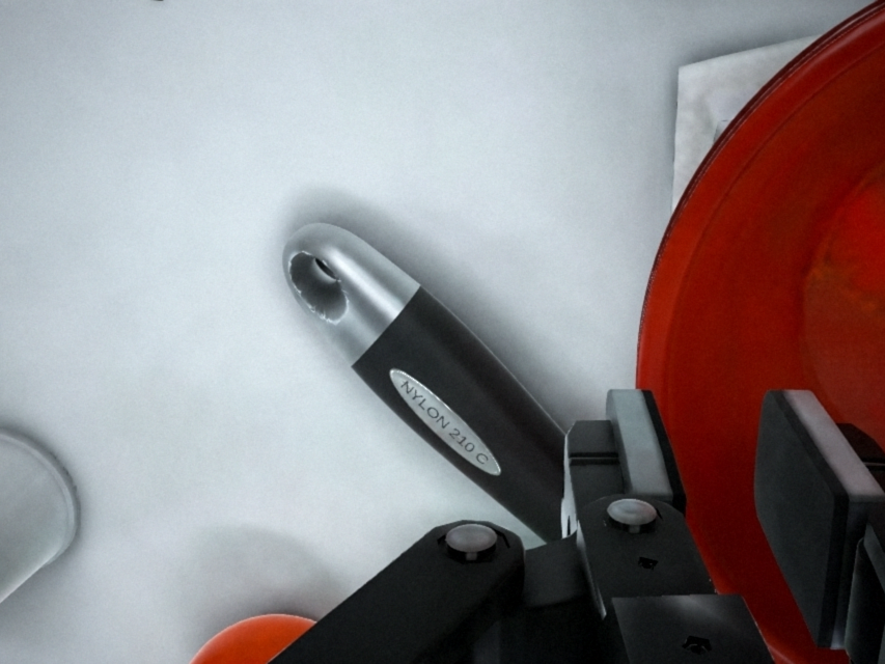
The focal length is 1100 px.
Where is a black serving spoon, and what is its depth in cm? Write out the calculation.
Location: (496, 409)
Edges: (397, 415), (477, 336)
Span in pixels = sqrt((477 - 397)**2 + (415 - 336)**2) = 112 px
True span ~ 2.8 cm
Depth = focal length * true span / span in pixels = 1100 * 2.8 / 112 = 27.5 cm
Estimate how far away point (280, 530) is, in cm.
31.7
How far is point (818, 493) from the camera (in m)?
0.139
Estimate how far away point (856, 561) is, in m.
0.128
